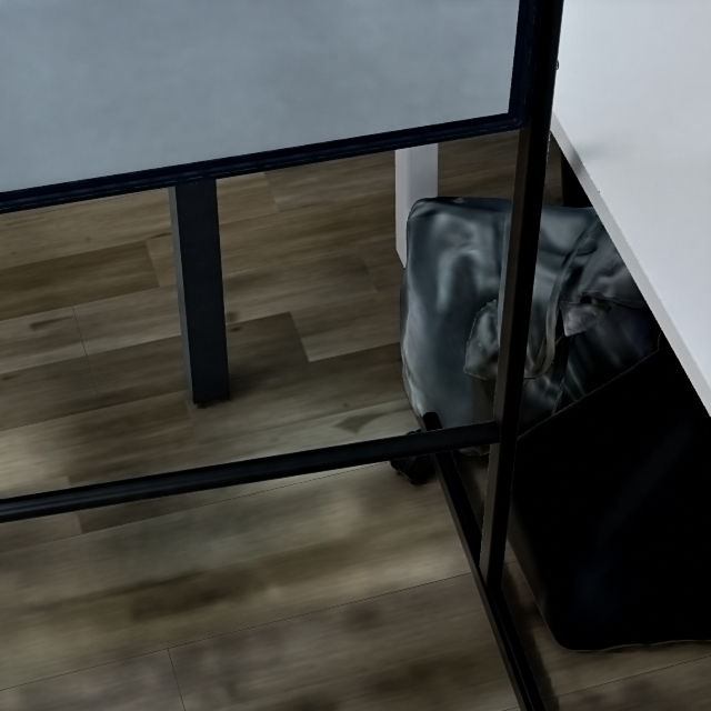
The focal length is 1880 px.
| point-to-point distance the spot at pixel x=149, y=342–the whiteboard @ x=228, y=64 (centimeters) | 109 |
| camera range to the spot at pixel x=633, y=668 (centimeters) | 228 |
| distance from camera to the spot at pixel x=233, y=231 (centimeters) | 278 |
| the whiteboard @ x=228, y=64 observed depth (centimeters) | 158 |
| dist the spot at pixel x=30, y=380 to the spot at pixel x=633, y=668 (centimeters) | 91 |
